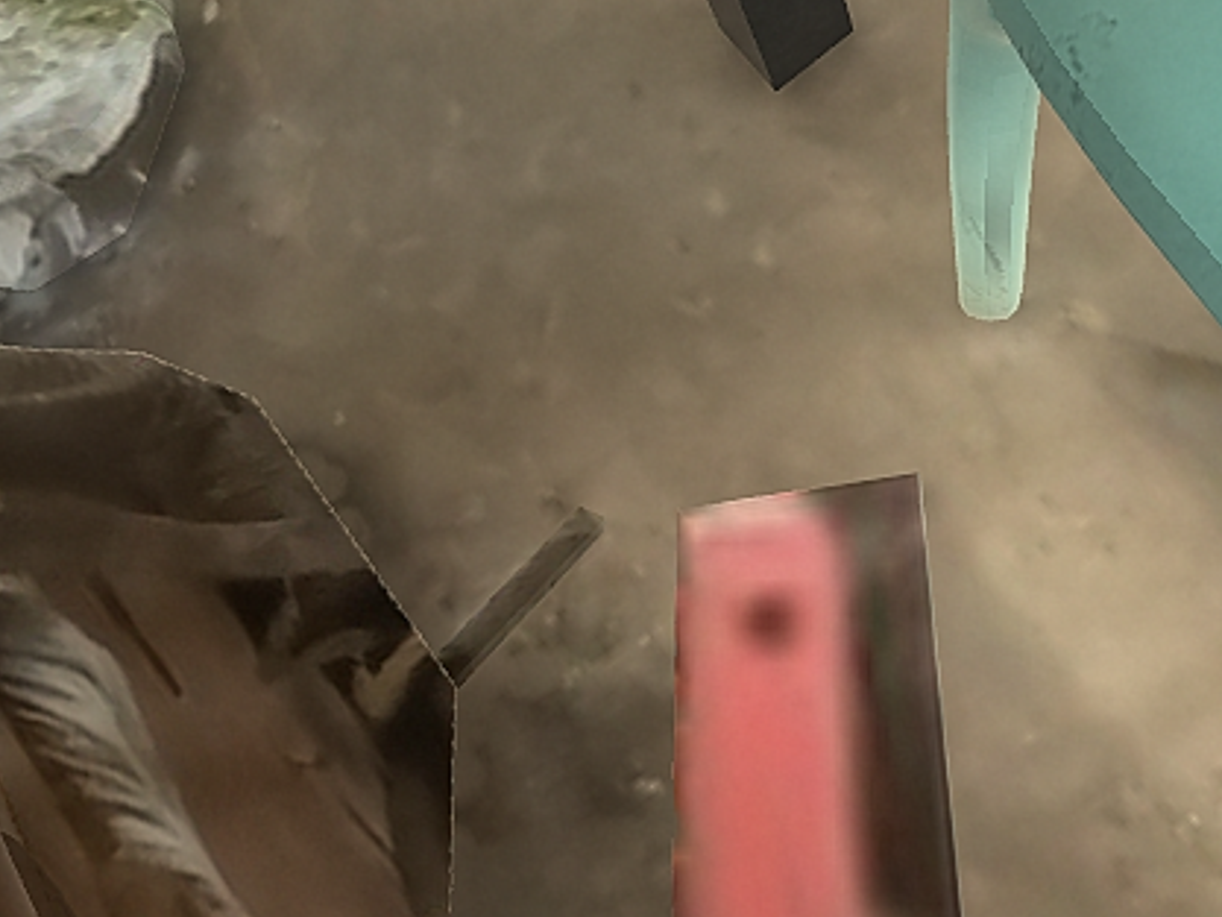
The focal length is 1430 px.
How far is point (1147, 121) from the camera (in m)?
0.206
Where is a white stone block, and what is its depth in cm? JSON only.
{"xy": [7, 139], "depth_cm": 68.0}
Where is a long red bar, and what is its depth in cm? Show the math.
Pixel: (821, 897)
Edge pixels: (674, 733), (945, 733)
Apparent size = 945 - 674 = 271 px
True size ≈ 1.8 cm
Distance from the camera = focal length × true size / apparent size = 1430 × 1.8 / 271 = 9.5 cm
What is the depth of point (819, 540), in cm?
9.9
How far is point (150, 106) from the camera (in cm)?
73.1
